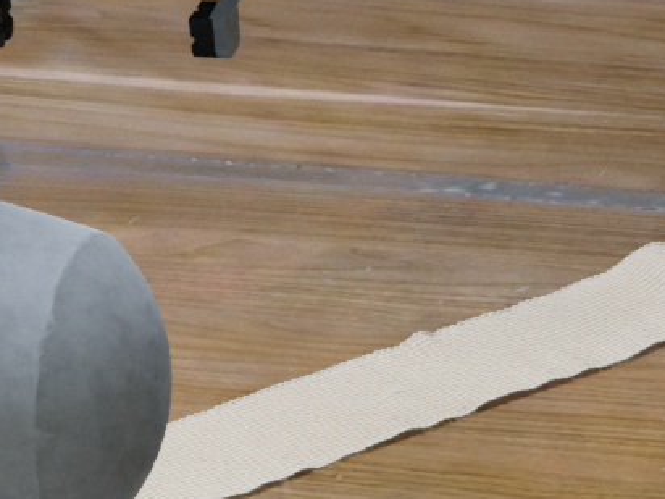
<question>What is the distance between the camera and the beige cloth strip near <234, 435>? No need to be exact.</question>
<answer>Its depth is about 1.6m.</answer>
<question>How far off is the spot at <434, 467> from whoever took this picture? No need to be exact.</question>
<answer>1.6m.</answer>
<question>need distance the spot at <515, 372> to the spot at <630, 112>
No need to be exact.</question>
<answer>Close to 0.3m.</answer>
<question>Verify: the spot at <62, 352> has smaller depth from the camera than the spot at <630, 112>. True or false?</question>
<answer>True</answer>
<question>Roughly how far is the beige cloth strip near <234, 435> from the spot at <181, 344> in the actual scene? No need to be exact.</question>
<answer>Roughly 0.1m.</answer>
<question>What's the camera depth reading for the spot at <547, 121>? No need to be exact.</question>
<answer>About 1.9m.</answer>
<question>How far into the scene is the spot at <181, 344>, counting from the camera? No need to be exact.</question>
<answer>Somewhere near 1.7m.</answer>
